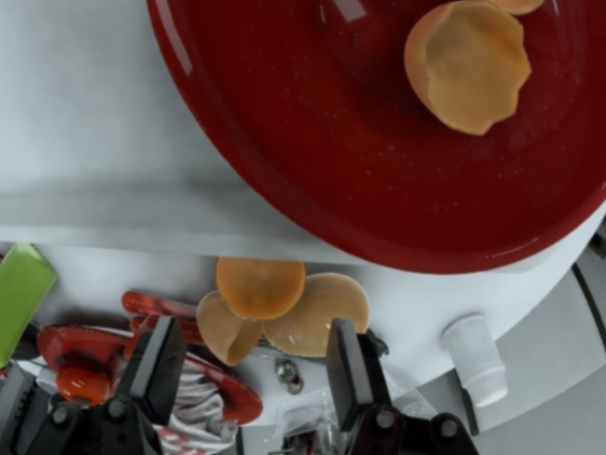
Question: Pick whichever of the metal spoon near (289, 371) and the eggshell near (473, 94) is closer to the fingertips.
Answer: The eggshell.

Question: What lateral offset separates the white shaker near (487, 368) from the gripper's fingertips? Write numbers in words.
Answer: Six inches to the right.

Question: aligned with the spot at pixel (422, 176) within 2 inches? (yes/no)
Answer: No.

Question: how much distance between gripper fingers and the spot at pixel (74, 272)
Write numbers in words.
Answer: Six inches.

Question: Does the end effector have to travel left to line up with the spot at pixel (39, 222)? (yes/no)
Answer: Yes.

